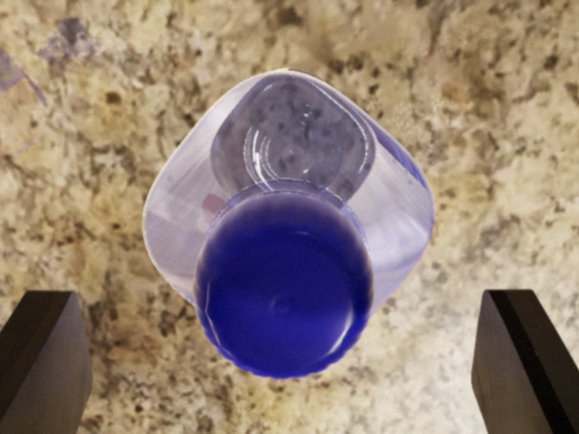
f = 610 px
### When you look at this photo, can you tell me which of the two, the spot at (x=291, y=376) or the spot at (x=64, y=248), is positioned farther away from the camera that took it? Reply in plain English.
The farther one is the spot at (x=64, y=248).

### Need depth of the spot at (x=20, y=113) from the camera. Round it. Reply in plain English.
I'd estimate 27 centimeters.

### i need the depth for the spot at (x=72, y=301)
Round it. Reply in plain English.
Close to 10 centimeters.

### If you measured straight from the spot at (x=103, y=231) to the spot at (x=190, y=34) with a ruler, what would you get? Round it. Reply in plain English.
Estimated: 10 centimeters.

### Kindly provide the distance between the spot at (x=20, y=113) and the spot at (x=72, y=301). Round it. Reply in plain English.
approx 20 centimeters

### From where this photo was taken, how far away is the spot at (x=13, y=80)? Round it. Reply in plain English.
Close to 27 centimeters.

